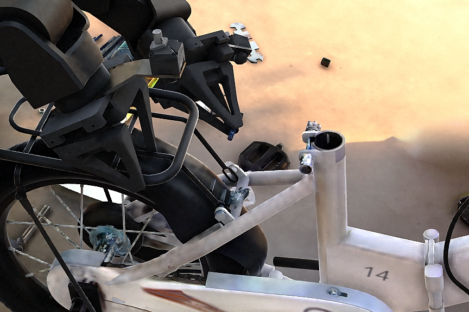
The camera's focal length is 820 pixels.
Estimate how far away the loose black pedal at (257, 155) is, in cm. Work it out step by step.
Real size ≈ 8.3 cm
Endpoints: (238, 157), (287, 154)
Size in the image = sqrt((287 - 238)^2 + (157 - 154)^2) = 49 px
Depth = focal length * real size / size in the image = 820 * 8.3 / 49 = 138.9 cm
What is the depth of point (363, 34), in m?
1.70
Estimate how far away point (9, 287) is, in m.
1.00
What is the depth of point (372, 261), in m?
0.86
